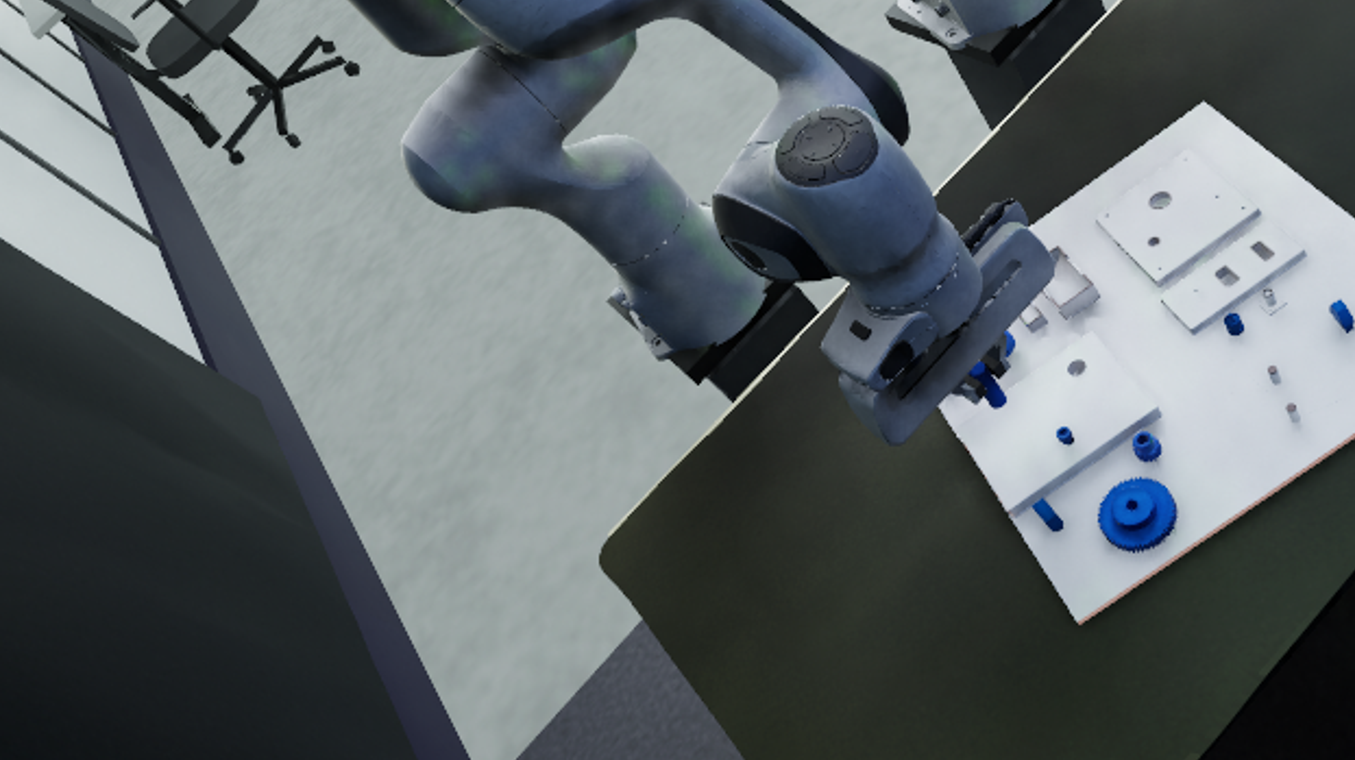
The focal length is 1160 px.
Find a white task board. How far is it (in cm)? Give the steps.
Location: (1125, 332)
Endpoints: (982, 473), (1354, 217)
Size in pixels = sqrt((1354 - 982)^2 + (473 - 217)^2) = 452 px
True size: about 38.3 cm
Depth = focal length * true size / size in pixels = 1160 * 38.3 / 452 = 98.3 cm
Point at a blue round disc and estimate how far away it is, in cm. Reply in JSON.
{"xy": [1136, 525], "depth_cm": 90.2}
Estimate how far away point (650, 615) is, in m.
1.120
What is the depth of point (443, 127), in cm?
102.0
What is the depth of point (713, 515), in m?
1.154
